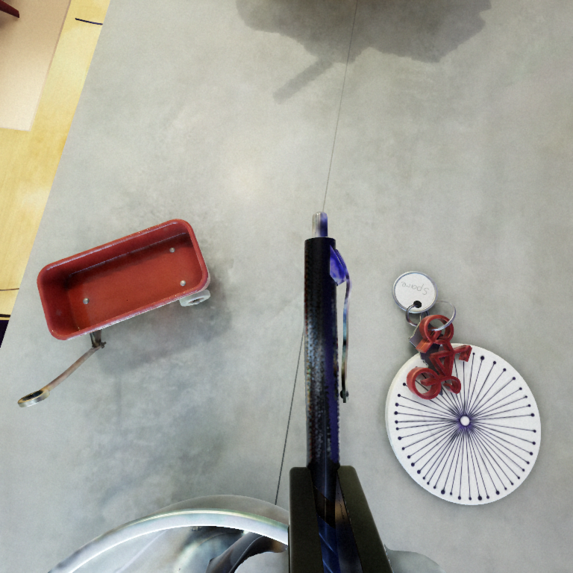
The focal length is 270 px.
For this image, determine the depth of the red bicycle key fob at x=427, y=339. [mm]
roughly 186 millimetres
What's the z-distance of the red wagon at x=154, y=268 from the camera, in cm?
roughly 18.6 centimetres
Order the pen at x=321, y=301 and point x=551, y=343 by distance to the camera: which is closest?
the pen at x=321, y=301
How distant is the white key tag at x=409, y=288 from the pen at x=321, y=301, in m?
roughly 0.140 metres
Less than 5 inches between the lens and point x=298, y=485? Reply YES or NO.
YES
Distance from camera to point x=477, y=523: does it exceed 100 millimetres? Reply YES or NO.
YES
